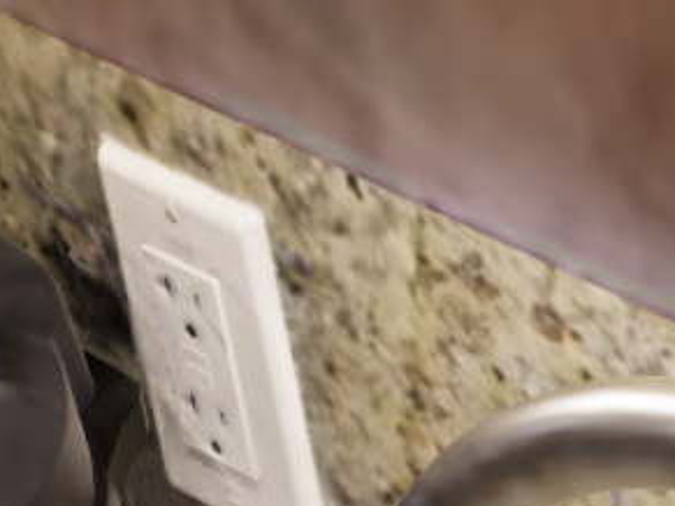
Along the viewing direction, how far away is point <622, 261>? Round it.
About 71 centimetres
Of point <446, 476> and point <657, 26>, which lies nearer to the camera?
Point <657, 26>
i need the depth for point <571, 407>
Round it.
About 114 centimetres
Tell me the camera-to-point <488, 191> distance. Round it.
About 73 centimetres
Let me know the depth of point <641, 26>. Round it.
About 68 centimetres
